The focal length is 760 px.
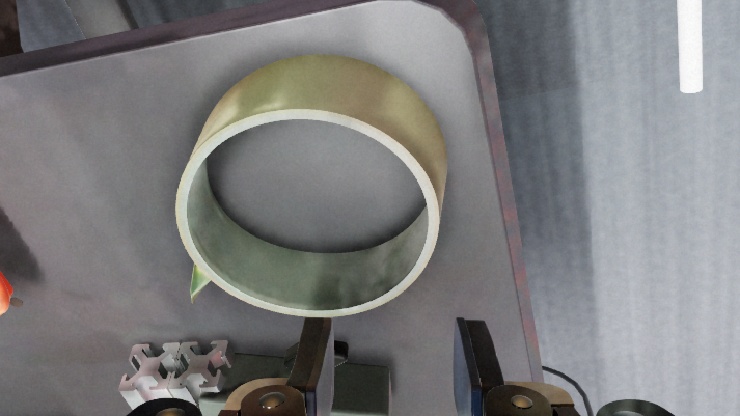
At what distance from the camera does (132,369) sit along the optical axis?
0.319 metres

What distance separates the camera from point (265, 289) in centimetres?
25.9

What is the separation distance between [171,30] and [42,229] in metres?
0.092

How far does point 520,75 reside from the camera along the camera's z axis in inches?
45.89

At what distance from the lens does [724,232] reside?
1.348m

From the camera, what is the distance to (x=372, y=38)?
22.2 centimetres

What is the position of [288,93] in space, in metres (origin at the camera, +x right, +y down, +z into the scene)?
(-0.023, -0.032, 0.215)

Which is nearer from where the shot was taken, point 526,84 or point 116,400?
point 116,400

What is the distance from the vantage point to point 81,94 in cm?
23.7

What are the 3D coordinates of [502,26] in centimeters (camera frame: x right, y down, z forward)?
(19.6, -26.8, 111.7)

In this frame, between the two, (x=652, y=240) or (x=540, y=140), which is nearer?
(x=540, y=140)

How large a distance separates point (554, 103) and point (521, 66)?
0.285 feet

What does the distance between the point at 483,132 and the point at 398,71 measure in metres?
0.035

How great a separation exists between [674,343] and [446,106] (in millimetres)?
1455

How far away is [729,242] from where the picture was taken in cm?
136.1

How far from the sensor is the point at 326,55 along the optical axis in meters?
0.225

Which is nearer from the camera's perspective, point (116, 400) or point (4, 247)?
point (4, 247)
